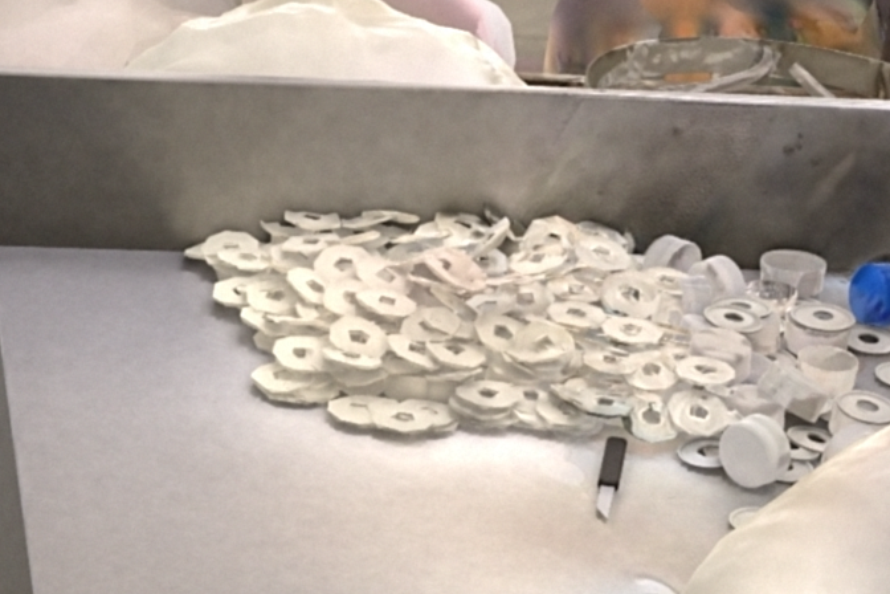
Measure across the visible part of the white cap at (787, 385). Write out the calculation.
Real size ≈ 5.9 cm
Endpoints: (765, 371), (822, 409)
Size in pixels = √((822 - 765)² + (409 - 371)²) = 69 px
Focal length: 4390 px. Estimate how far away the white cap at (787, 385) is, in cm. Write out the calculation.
Distance = focal length × real size / size in pixels = 4390 × 5.9 / 69 = 375.4 cm
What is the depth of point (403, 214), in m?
3.994
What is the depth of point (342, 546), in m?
3.515
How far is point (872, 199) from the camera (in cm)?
409.7
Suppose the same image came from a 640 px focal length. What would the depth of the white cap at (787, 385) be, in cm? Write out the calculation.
Distance = focal length × real size / size in pixels = 640 × 5.9 / 69 = 54.7 cm
